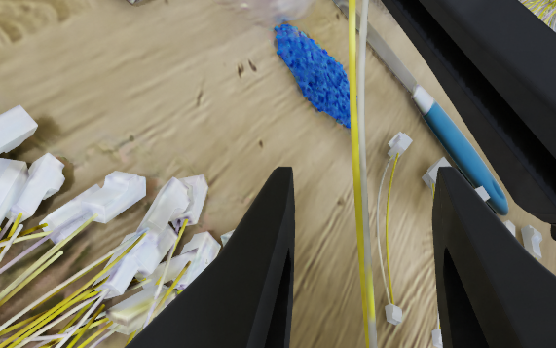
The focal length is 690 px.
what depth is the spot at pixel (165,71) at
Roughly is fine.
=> 34 cm, roughly.
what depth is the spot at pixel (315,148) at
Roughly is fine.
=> Approximately 39 cm.
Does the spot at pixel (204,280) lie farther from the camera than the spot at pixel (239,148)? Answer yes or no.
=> No.
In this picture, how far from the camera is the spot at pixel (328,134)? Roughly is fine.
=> Somewhere near 41 cm.
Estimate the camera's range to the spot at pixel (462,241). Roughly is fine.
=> The camera is 10 cm from the spot at pixel (462,241).
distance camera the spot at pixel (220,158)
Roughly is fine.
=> 34 cm from the camera.
